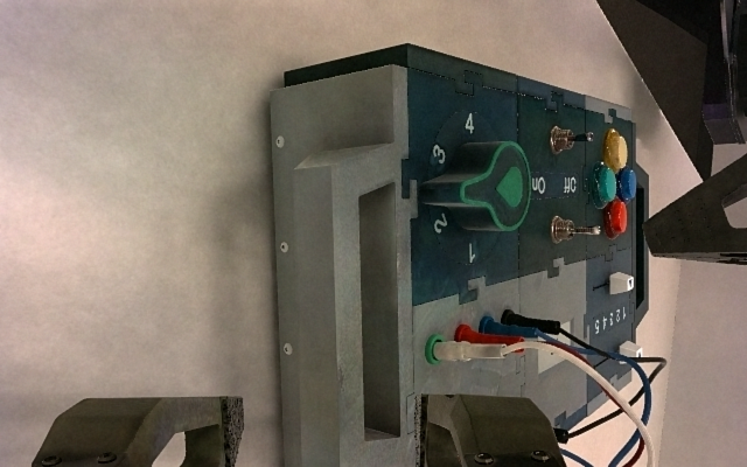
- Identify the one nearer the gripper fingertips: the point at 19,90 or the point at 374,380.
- The point at 374,380.
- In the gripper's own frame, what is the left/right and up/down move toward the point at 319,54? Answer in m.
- Left by 0.014 metres; up by 0.145 metres.
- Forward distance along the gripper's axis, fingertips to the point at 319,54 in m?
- About 0.136 metres.
